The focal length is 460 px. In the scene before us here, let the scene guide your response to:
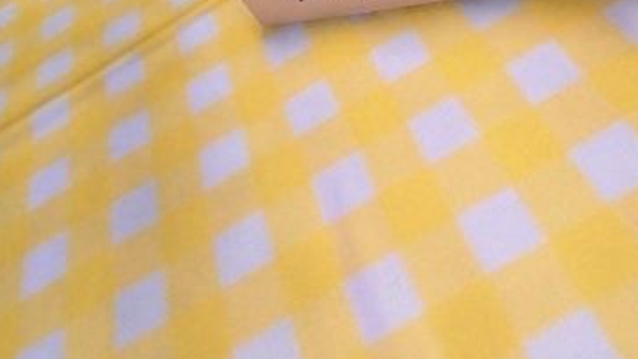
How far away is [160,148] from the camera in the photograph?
11.76 inches

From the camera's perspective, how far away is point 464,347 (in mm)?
164

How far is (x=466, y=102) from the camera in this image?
204 mm

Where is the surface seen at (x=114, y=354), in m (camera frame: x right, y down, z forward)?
(-0.082, 0.076, 0.251)

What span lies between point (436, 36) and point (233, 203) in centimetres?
13.3

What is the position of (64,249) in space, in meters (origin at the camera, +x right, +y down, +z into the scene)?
(-0.122, 0.034, 0.300)

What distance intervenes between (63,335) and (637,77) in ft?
0.959

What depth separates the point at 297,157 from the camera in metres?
0.244

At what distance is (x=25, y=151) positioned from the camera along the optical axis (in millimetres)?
362

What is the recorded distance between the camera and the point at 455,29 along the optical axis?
0.224 meters

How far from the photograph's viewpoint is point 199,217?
0.260 m

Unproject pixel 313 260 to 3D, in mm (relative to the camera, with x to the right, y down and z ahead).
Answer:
(2, 35, 214)

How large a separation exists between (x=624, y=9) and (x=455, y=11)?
0.086m

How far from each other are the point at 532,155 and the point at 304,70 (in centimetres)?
14.1

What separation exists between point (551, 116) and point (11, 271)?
0.970ft

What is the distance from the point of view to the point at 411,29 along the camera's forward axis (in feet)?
0.787

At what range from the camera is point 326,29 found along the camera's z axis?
273mm
